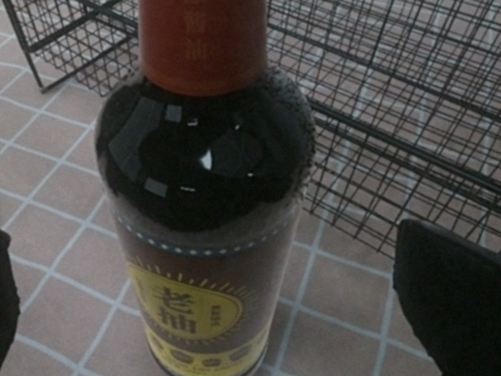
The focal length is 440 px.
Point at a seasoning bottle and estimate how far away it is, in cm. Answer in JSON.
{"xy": [216, 155], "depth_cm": 9.8}
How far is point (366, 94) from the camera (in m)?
0.36
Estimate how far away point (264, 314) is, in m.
0.16
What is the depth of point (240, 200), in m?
0.10
